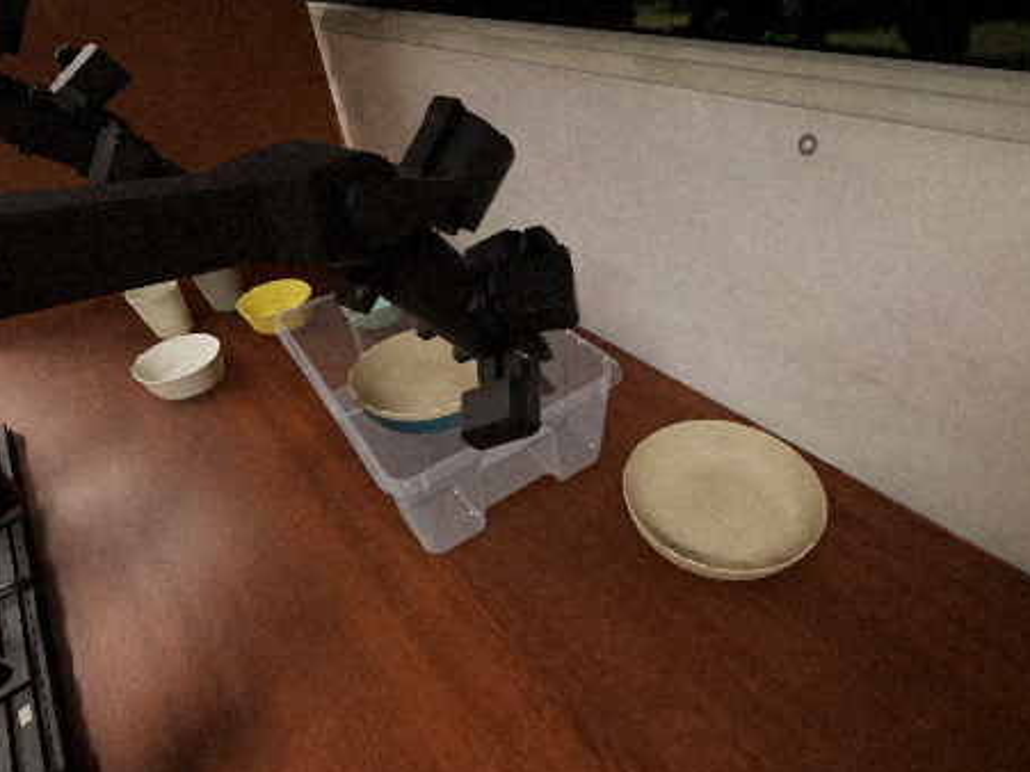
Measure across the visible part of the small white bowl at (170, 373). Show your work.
True span ≈ 12.6 cm
Edge pixels: (142, 381), (221, 354)
Apparent span = sqrt((221 - 142)^2 + (381 - 354)^2) = 83 px
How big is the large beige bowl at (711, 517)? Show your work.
True span ≈ 19.9 cm
Edge pixels: (626, 500), (826, 500)
Apparent span = 826 - 626 = 200 px
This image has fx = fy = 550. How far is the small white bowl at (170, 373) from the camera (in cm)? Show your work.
Depth = focal length * true span / apparent span = 550 * 12.6 / 83 = 83.5 cm
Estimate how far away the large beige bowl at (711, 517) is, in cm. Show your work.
Depth = focal length * true span / apparent span = 550 * 19.9 / 200 = 54.7 cm
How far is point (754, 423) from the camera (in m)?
0.702
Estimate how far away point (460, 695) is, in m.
0.478
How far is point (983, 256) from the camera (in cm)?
43.4
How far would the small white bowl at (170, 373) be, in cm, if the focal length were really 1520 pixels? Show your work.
Depth = focal length * true span / apparent span = 1520 * 12.6 / 83 = 230.7 cm
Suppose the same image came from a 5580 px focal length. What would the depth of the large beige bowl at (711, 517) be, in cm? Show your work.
Depth = focal length * true span / apparent span = 5580 * 19.9 / 200 = 555.2 cm
